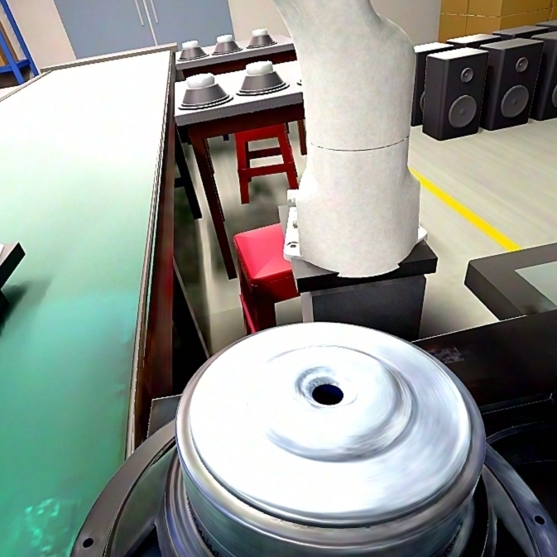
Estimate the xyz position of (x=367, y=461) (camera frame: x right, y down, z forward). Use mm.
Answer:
(25, 51, 109)

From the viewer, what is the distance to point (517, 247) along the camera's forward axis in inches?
69.30

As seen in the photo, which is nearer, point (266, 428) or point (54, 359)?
point (266, 428)

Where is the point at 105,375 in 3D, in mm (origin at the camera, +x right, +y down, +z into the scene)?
(-189, 109, 458)

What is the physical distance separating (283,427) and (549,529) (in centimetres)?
14.2

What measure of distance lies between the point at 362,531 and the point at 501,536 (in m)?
0.10

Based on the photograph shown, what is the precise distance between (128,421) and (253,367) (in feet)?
0.95

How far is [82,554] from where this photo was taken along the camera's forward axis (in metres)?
0.16

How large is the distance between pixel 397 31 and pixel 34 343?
0.53 meters

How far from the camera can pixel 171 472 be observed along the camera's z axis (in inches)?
5.78

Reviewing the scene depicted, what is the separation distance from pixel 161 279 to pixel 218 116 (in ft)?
3.21

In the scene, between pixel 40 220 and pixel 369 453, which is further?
pixel 40 220

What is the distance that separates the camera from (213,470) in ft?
0.36

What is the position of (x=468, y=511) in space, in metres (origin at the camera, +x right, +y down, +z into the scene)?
(0.063, 0.077, 0.128)

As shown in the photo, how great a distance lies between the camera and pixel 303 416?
0.12 m

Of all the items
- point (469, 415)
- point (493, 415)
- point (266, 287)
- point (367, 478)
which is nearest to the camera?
point (367, 478)

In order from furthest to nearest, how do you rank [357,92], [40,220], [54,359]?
[40,220] → [54,359] → [357,92]

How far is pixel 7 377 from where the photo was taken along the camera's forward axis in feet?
1.57

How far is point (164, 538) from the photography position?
13.0 centimetres

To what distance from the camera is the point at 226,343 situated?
1.53 m

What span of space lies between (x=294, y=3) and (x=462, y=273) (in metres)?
1.51

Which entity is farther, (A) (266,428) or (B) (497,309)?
(B) (497,309)

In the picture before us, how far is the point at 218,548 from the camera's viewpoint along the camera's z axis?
0.11m
